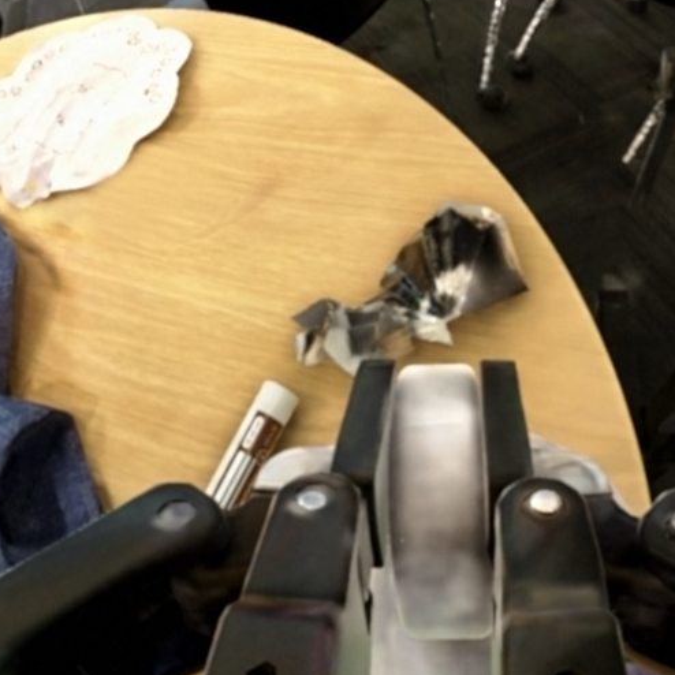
Which sits further from the lens, the brown white marker at <258, 444> or the white doily at <82, 159>?
Answer:
The white doily
Tell me the distance from the viewpoint to point <615, 282>. No need to be exact.
Answer:
107 cm
From the camera's point of view, which is nearer: point <511, 336> or point <508, 125>?
Answer:
Point <511, 336>
What distance is point <235, 135> from the camera at? No need to be exact.
Answer:
40 cm
Point <157, 599> closer than 14 cm to the lens?
Answer:
Yes
